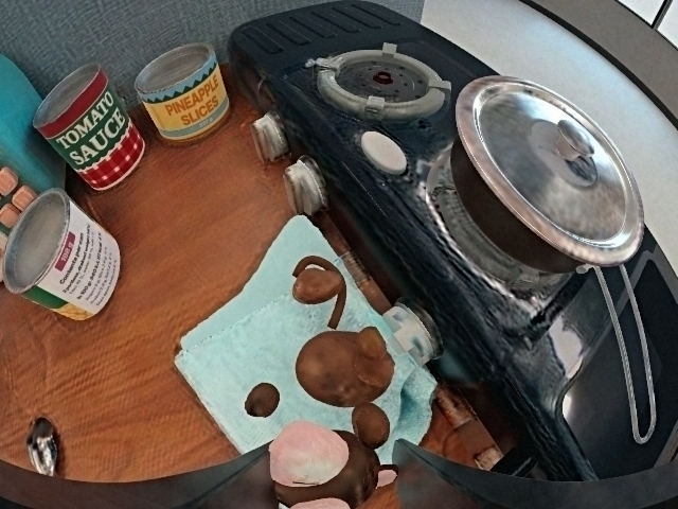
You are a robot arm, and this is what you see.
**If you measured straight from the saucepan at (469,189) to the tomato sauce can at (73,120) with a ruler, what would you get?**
Around 22.9 centimeters.

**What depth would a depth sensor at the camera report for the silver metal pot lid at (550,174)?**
Around 9.0 centimeters.

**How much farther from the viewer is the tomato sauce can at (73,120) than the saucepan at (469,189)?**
Around 2.2 centimeters.

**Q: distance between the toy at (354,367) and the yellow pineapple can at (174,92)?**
Around 20.0 centimeters.

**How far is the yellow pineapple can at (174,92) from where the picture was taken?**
Around 16.3 centimeters.

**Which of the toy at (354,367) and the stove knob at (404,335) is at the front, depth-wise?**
The toy.

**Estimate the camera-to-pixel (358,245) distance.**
Around 15.1 centimeters.

